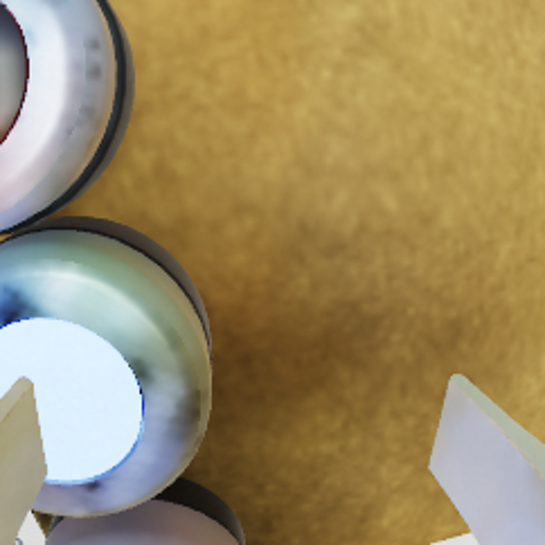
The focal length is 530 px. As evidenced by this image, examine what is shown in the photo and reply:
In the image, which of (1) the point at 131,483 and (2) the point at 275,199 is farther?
(2) the point at 275,199

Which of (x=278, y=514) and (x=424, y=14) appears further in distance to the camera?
(x=278, y=514)

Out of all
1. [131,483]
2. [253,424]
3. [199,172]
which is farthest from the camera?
[253,424]

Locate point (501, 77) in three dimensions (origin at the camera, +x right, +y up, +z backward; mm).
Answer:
(67, 56, -137)

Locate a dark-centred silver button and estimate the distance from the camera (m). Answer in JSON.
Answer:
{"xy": [73, 66], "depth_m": 0.088}

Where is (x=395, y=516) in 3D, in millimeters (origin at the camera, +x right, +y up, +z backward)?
(47, -88, -176)

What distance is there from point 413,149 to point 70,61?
3.59 inches

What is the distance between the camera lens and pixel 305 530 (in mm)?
172

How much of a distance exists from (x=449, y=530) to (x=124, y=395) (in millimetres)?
148

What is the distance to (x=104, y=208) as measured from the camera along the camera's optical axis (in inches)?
5.20

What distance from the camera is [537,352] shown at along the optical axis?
0.539ft

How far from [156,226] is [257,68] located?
49 mm

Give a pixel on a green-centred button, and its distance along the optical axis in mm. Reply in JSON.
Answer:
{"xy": [208, 534], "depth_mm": 139}

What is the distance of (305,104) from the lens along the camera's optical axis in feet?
0.433

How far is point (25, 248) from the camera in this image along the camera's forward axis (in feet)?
0.325

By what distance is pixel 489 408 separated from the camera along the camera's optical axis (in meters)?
0.070

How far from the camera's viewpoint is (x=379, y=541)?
7.07 inches

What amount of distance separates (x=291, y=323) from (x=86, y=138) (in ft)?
0.256

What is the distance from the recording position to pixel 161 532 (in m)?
0.129
